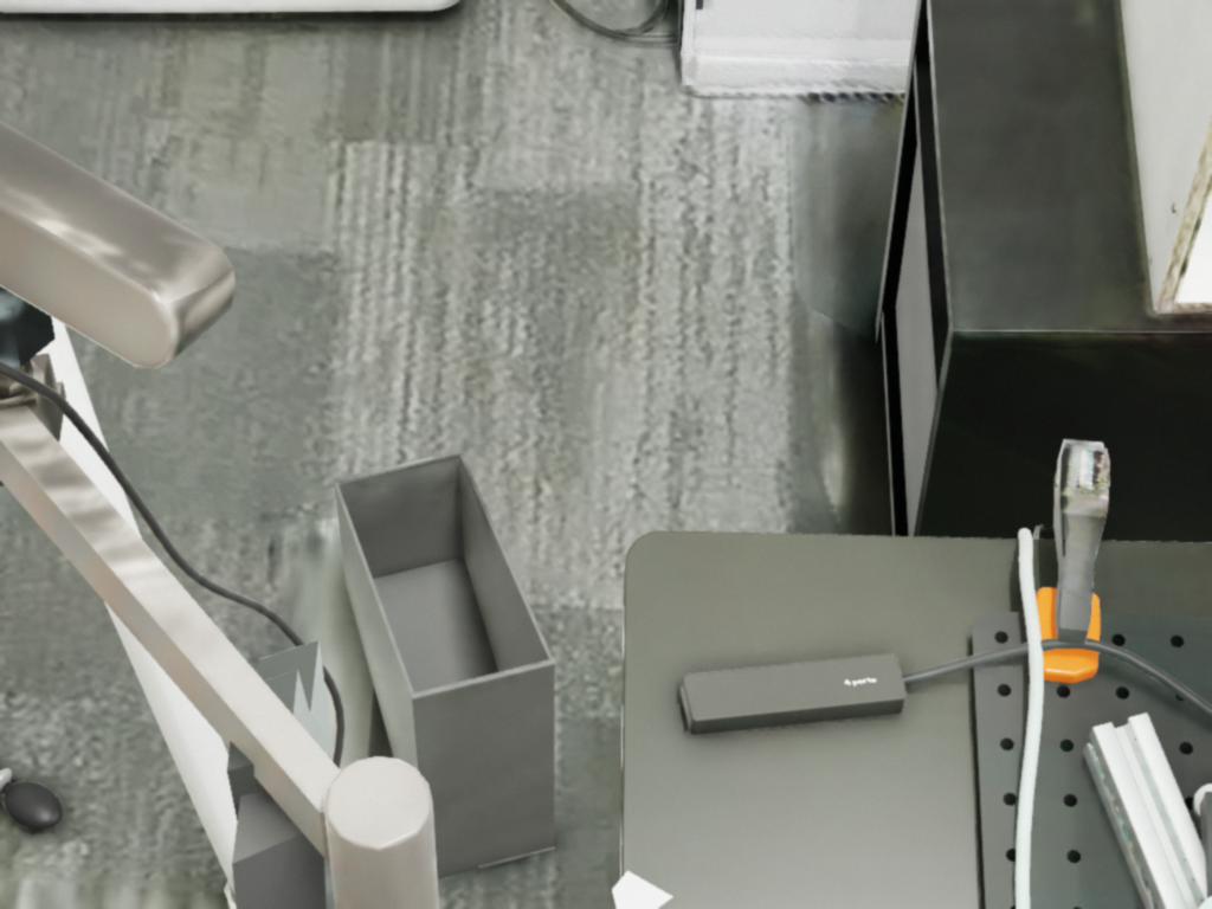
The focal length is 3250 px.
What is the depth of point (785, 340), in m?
2.55
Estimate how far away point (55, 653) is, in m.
2.40
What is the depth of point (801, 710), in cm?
138.2
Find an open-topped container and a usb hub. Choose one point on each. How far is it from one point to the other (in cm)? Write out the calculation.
Open-topped container: pixel (401, 555), depth: about 241.4 cm
Usb hub: pixel (804, 689), depth: about 138.6 cm
Difference in the image plane: about 23.8 cm
Depth difference = 241.4 - 138.6 = 102.8 cm
Straight-line distance = sqrt(difference in the image plane^2 + depth difference^2) = sqrt(23.8^2 + 102.8^2) = 105.5 cm
